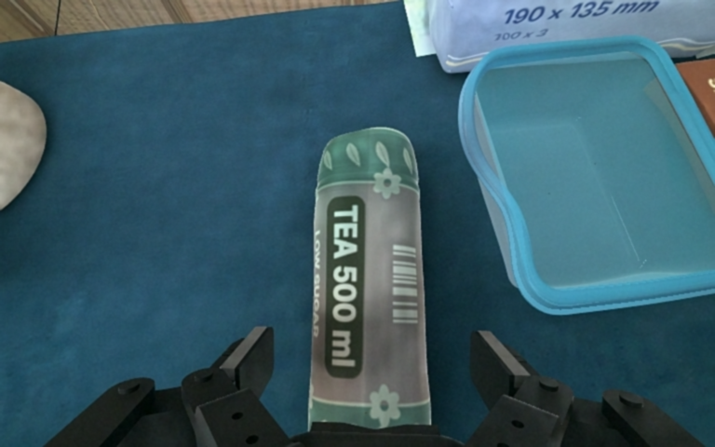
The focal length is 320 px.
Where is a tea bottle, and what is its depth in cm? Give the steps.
Position in the image: (390, 331)
Opposite edges: (313, 280), (423, 277)
Size in pixels = √((423 - 313)² + (280 - 277)²) = 110 px
Real size ≈ 5.5 cm
Depth = focal length · real size / size in pixels = 320 · 5.5 / 110 = 16.0 cm
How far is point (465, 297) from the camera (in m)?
0.199
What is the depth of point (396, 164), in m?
0.164
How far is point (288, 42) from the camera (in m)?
0.263
